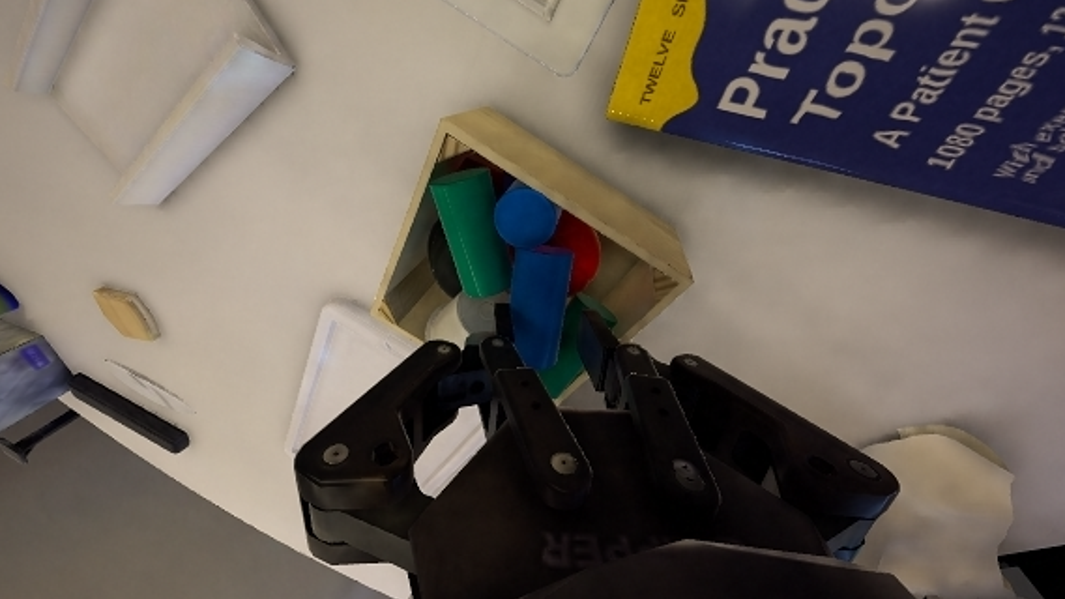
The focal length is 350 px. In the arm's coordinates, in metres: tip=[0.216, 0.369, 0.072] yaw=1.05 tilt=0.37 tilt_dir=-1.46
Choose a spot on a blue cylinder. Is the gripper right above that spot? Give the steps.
Blue cylinder: at (532, 223)
Spot straight below the gripper: (551, 295)
Gap right in the image ≈ -0.015 m
Gap up in the image ≈ 0.044 m
Image right, in the arm's axes = (cos(yaw), sin(yaw)) = (cos(1.05), sin(1.05)) = (0.498, 0.867)
Image up, in the arm's axes = (-sin(yaw), cos(yaw)) = (-0.867, 0.498)
Move = gap right * image right + gap up * image up = -0.015 * (0.498, 0.867) + 0.044 * (-0.867, 0.498) = (-0.046, 0.009) m
Target = tip + move = (0.216, 0.369) + (-0.046, 0.009) = (0.170, 0.378) m
Distance to move = sqrt((-0.046)^2 + 0.009^2) = 0.047 m
Lined up (within 0.02 m)? 0.047 >= 0.02, so no
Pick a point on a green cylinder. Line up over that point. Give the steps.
Green cylinder: at (489, 259)
Spot straight below the gripper: (551, 295)
Gap right in the image ≈ -0.032 m
Gap up in the image ≈ 0.022 m
Image right, in the arm's axes = (cos(yaw), sin(yaw)) = (cos(1.05), sin(1.05)) = (0.498, 0.867)
Image up, in the arm's axes = (-sin(yaw), cos(yaw)) = (-0.867, 0.498)
Move = gap right * image right + gap up * image up = -0.032 * (0.498, 0.867) + 0.022 * (-0.867, 0.498) = (-0.035, -0.017) m
Target = tip + move = (0.216, 0.369) + (-0.035, -0.017) = (0.181, 0.352) m
Distance to move = sqrt((-0.035)^2 + (-0.017)^2) = 0.039 m
Lined up before moving (within 0.02 m)? 0.039 >= 0.02, so no
